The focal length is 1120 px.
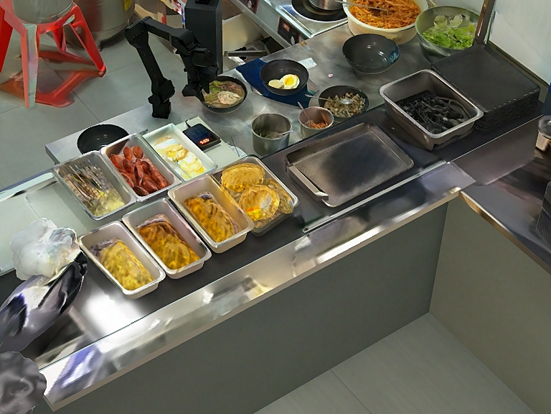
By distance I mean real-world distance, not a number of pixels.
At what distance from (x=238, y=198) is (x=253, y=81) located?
814 mm

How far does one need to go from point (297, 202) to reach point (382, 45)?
1116mm

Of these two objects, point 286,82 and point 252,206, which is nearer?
point 252,206

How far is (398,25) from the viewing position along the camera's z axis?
4.741 meters

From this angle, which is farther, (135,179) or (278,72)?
(278,72)

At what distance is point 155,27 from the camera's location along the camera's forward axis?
4.098 meters

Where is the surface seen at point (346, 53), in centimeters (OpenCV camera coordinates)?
(29.6, -63.5, 464.8)

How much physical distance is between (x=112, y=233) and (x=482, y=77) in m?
1.563

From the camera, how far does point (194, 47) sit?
4.055 m

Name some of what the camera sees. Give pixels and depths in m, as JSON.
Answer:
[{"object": "red stool", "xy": [30, 49], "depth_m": 5.434}, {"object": "wide empty black bowl", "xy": [369, 46], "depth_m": 4.707}, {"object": "grey serving tray", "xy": [334, 179], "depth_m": 4.031}, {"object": "fried egg patty", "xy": [266, 197], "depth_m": 3.815}]

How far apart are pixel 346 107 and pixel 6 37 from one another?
2.083 m

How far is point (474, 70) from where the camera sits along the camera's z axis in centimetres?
435.7

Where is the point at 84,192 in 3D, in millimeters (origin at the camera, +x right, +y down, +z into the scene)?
(-666, -49, 3906)

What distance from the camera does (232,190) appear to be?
12.805 feet

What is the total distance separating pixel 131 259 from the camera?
12.074ft

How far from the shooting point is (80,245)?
3.694 meters

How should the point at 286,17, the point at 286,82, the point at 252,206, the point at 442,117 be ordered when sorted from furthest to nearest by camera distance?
the point at 286,17, the point at 286,82, the point at 442,117, the point at 252,206

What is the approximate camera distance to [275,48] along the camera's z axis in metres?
5.508
